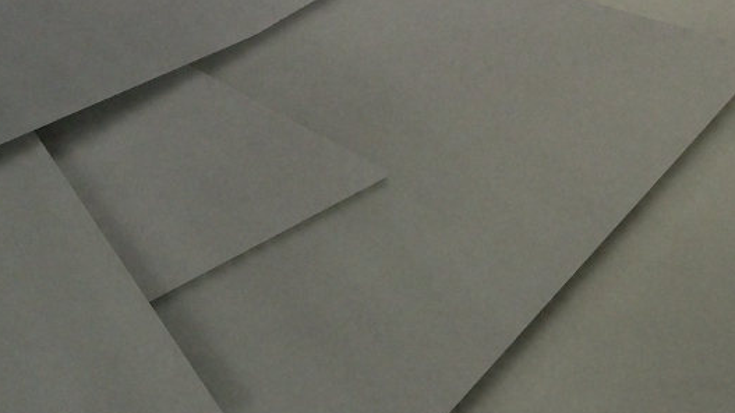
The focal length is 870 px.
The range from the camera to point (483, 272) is 9.2 cm.
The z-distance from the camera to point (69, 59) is 12.1 cm.
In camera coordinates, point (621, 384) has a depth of 8.3 cm.
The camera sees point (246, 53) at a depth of 13.6 cm.
